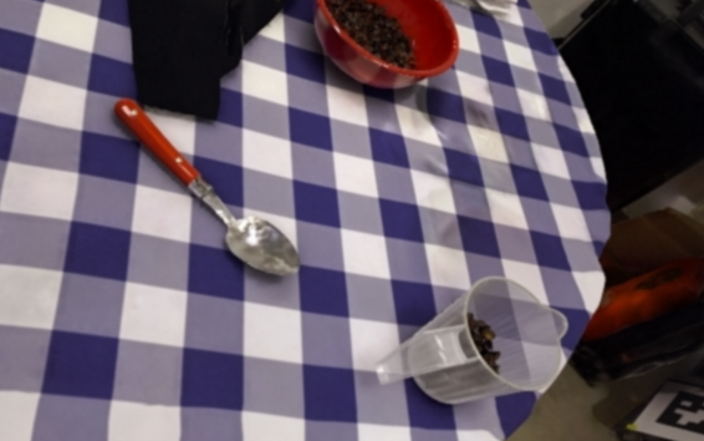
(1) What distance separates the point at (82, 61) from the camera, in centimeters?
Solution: I'd estimate 46.5 cm.
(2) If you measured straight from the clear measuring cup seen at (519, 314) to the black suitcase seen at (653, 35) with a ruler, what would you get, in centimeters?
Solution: It comes to 114.1 cm.
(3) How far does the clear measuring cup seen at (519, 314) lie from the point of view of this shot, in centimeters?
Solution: I'd say 46.4 cm.
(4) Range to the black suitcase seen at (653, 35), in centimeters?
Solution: I'd say 137.6 cm.
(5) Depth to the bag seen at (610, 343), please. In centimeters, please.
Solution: The bag seen at (610, 343) sits about 154.1 cm away.
